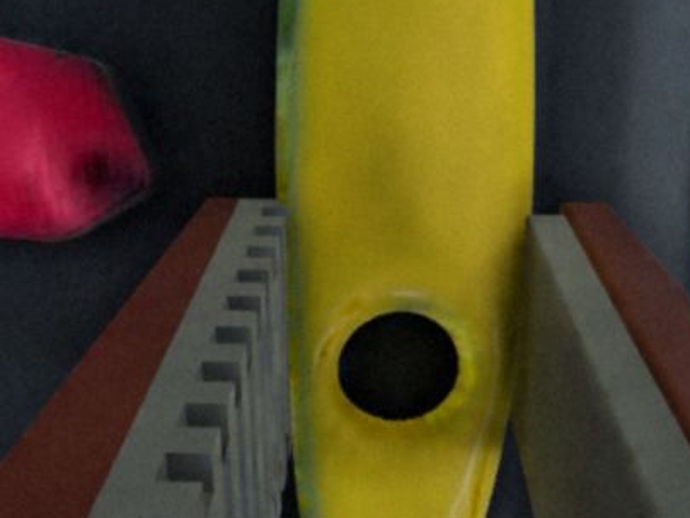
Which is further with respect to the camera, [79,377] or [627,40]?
[627,40]

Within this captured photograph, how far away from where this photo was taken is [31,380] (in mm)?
78

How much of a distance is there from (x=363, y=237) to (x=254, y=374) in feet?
0.064

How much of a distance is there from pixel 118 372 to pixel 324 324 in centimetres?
2.5

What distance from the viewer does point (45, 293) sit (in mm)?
77

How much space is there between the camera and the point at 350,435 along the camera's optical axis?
70 mm

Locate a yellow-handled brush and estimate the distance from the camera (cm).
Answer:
(377, 512), 7.0 cm

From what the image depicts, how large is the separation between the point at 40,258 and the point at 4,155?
11 mm

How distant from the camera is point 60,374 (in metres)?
0.078

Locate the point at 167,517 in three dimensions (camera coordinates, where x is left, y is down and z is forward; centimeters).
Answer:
(0.7, 1.0, 3.5)

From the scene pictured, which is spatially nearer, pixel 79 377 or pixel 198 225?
pixel 79 377

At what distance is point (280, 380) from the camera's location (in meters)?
0.064

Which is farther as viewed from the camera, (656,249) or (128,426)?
(656,249)

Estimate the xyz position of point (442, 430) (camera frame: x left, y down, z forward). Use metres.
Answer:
(-0.008, 0.013, 0.070)

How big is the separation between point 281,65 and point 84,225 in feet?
0.066

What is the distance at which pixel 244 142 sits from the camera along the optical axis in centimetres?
7.5

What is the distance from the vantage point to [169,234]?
0.250 ft

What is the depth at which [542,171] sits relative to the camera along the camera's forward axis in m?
0.074
